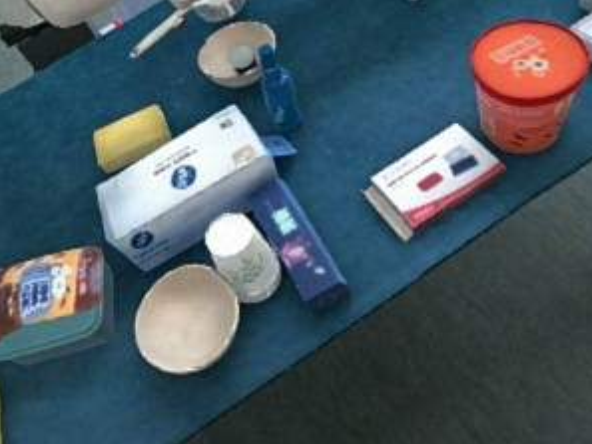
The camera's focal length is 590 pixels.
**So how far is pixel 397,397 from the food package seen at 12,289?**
0.926 meters.

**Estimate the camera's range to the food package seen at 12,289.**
0.674 meters.

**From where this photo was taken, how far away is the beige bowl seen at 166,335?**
0.686 meters.

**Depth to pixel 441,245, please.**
0.687 meters.

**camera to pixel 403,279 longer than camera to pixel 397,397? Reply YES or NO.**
NO.

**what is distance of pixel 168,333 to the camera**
0.688 meters.

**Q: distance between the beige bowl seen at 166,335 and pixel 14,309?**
0.176 meters.

